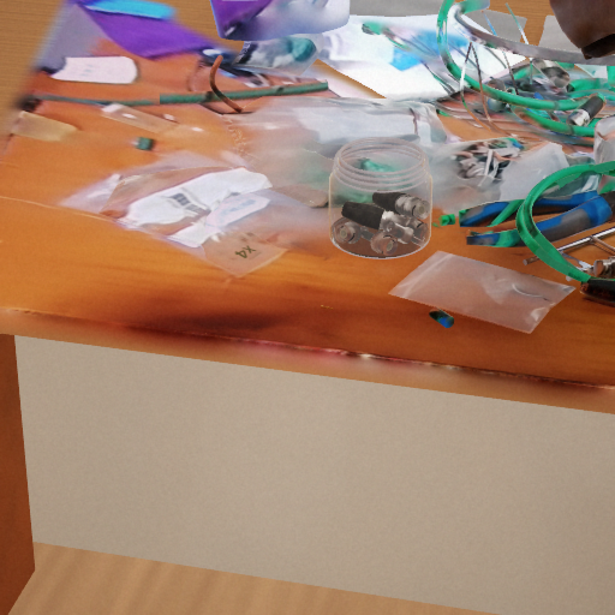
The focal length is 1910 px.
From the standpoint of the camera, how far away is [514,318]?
1211 mm

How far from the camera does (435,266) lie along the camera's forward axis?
127.2cm

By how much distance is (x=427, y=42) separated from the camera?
156.2cm

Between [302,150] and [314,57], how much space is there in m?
0.18

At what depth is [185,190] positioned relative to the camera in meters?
1.34

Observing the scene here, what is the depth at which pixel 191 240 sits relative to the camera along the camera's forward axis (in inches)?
51.41

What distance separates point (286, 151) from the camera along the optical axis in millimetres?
1393

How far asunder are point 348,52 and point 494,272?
0.35 metres

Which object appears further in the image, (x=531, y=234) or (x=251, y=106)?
(x=251, y=106)

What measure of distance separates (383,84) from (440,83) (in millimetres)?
45

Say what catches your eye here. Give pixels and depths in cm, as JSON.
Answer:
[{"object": "small printed bag", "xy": [226, 252], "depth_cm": 129.0}, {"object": "label bag", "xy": [162, 202], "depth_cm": 133.8}, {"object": "clear zip bag", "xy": [501, 291], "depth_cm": 124.2}]

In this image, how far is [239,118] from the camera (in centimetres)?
147.3

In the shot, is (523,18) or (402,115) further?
(523,18)

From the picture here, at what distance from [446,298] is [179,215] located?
20.9 centimetres

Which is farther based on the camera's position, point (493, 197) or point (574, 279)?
point (493, 197)

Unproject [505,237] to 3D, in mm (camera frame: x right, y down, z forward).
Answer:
(134, -48, 1289)

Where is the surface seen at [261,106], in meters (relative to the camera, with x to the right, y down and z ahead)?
(-0.036, -0.157, 1.483)

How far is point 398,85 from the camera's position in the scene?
1.49 meters
